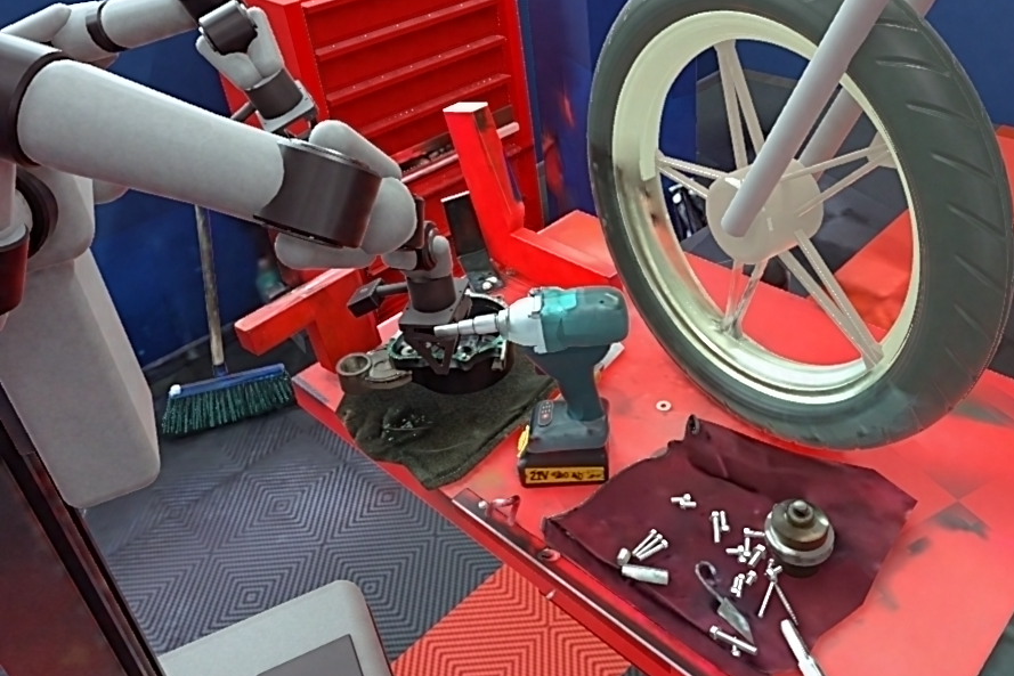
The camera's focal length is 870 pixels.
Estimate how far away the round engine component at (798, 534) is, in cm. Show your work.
Physical size: about 8.0 cm
Edge pixels: (783, 500), (815, 573)
Size in the image = sqrt((815 - 783)^2 + (573 - 500)^2) = 80 px
Depth = focal length * physical size / size in the image = 870 * 8.0 / 80 = 87.0 cm
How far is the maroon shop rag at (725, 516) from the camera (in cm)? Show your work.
Physical size: about 28.6 cm
Edge pixels: (647, 458), (852, 611)
Size in the image = sqrt((852 - 647)^2 + (611 - 458)^2) = 256 px
Depth = focal length * physical size / size in the image = 870 * 28.6 / 256 = 97.2 cm
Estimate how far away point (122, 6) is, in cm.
106.6
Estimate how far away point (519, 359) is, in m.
1.238
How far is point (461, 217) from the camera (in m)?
1.469
